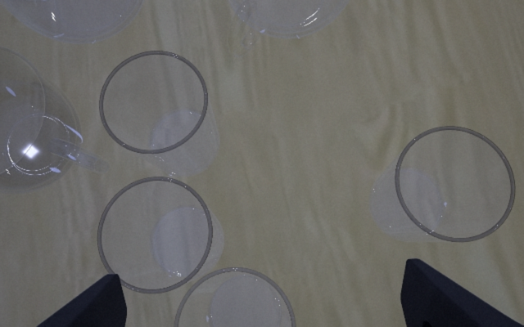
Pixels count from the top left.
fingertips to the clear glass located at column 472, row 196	0.17 m
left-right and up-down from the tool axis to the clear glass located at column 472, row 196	right: 0.11 m / down: 0.05 m
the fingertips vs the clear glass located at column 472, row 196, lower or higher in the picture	lower
